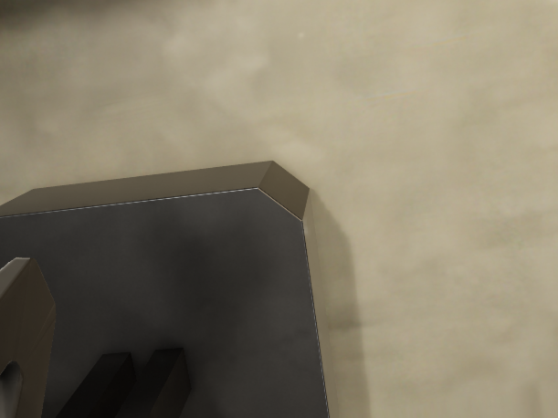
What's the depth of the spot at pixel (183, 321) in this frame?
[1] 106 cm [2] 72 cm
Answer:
1
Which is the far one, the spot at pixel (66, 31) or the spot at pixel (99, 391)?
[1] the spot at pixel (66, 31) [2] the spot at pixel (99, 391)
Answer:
1
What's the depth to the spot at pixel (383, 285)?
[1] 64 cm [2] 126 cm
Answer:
2
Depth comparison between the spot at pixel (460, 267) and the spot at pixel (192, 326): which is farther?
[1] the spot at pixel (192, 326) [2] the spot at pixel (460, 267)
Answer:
2
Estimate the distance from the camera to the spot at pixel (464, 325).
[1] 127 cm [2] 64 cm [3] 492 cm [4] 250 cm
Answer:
1
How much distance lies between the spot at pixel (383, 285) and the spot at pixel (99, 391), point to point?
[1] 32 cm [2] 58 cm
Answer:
2
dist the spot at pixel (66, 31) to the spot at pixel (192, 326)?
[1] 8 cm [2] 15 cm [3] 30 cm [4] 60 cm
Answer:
4
